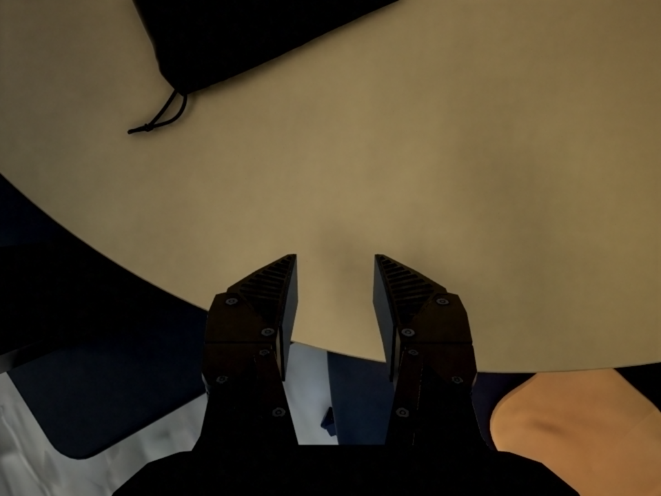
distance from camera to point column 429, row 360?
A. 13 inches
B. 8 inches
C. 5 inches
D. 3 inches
C
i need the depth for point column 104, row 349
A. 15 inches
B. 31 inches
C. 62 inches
B
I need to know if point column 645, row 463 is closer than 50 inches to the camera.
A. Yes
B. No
A
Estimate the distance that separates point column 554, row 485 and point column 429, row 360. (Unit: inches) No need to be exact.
2 inches
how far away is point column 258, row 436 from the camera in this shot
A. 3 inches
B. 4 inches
B
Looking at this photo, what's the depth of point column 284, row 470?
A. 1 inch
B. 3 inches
B
